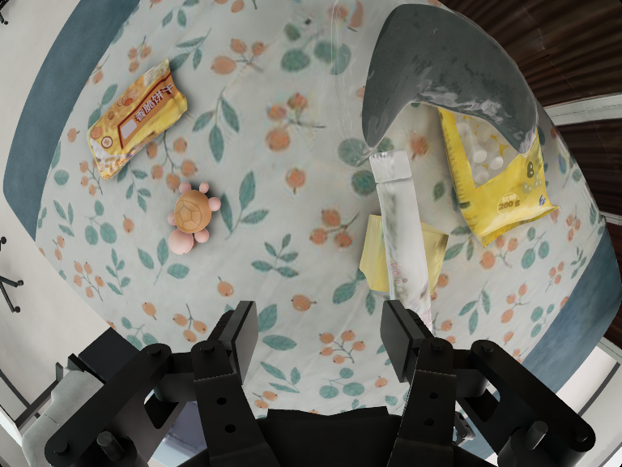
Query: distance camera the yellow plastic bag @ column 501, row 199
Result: Approximately 25.8 centimeters
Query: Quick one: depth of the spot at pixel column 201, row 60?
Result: Approximately 26.1 centimeters
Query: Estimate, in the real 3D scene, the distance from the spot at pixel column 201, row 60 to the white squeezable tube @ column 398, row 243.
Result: Approximately 30.7 centimeters
